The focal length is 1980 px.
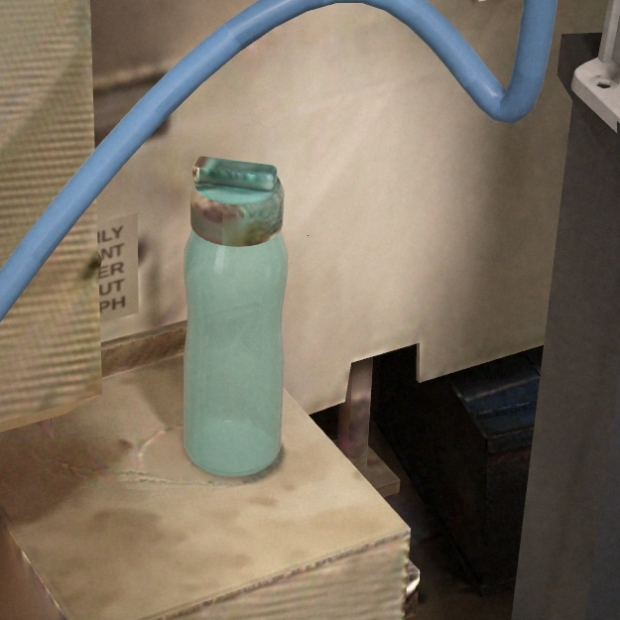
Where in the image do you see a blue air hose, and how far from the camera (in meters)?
(147, 108), 0.734 meters

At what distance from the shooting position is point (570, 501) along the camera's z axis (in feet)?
4.170

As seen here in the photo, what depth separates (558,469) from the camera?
1.293 metres

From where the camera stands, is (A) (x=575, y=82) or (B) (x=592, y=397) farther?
(B) (x=592, y=397)

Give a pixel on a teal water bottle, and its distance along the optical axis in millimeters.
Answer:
(227, 326), 1362 millimeters

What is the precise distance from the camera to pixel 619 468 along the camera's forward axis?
119.4cm

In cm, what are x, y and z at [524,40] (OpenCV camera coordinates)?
(7.8, -9.8, 72.3)

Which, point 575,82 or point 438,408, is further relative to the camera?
point 438,408

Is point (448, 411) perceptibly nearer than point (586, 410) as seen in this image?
No

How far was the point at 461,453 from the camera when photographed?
183.9cm

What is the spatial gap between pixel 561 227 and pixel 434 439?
0.688 metres

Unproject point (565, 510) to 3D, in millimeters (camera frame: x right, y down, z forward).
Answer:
(166, 130, 1283)

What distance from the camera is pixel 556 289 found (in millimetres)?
1274

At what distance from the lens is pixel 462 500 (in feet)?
6.107

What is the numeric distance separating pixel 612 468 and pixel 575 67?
241 mm

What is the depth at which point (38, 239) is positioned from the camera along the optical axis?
0.740 meters

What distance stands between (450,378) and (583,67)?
0.729m

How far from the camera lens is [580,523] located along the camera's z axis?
1.252m

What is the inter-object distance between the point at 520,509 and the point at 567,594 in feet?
1.722
